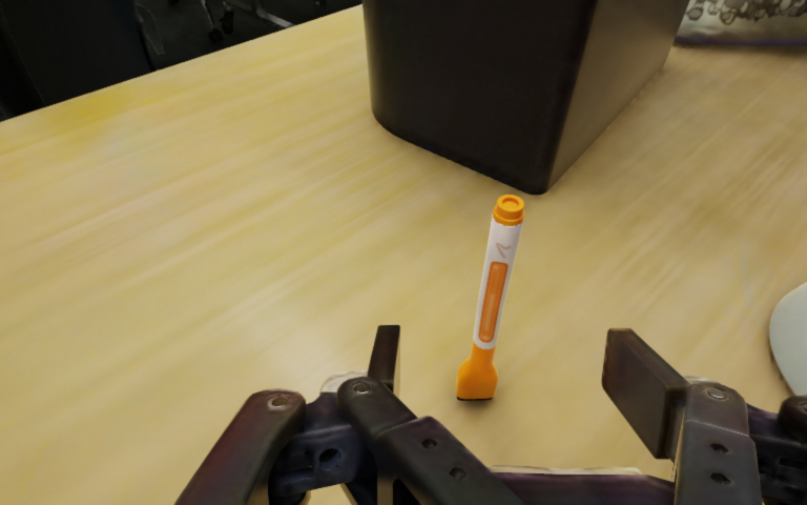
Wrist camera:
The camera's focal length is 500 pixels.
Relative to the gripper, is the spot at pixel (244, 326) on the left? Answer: yes
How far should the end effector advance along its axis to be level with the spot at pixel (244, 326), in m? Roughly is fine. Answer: 0.10
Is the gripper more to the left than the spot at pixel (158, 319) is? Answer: no
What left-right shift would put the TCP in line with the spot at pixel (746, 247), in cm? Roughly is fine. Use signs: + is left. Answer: -19
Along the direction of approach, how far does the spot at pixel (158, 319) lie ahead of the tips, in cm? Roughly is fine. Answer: 10
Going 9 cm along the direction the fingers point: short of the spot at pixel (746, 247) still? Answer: yes
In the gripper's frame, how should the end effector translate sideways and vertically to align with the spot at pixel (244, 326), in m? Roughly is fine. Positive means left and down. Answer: (0.12, 0.04)
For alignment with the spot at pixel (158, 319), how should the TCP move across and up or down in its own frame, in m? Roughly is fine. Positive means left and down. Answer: (0.17, 0.04)
